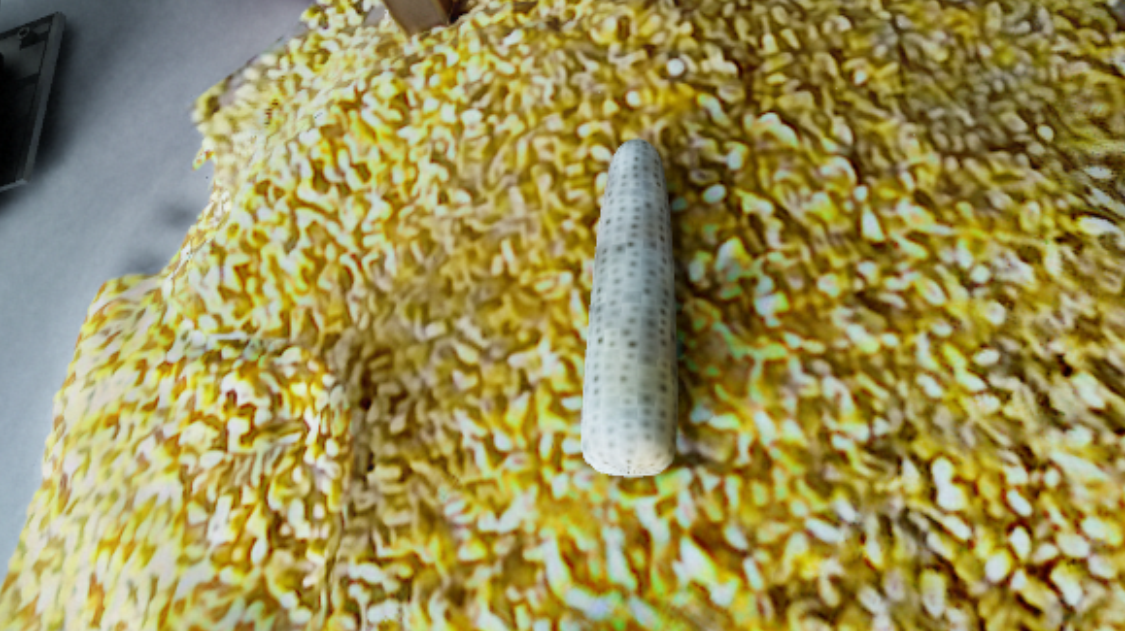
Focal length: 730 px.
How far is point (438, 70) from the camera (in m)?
0.405
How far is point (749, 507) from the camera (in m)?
0.253
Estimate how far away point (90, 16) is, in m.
0.588
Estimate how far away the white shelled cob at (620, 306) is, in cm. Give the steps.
Physical size: about 3.1 cm
Edge pixels: (590, 306), (675, 306)
Size in pixels = 675 - 590 = 85 px
Distance = focal length * physical size / size in pixels = 730 * 3.1 / 85 = 26.6 cm
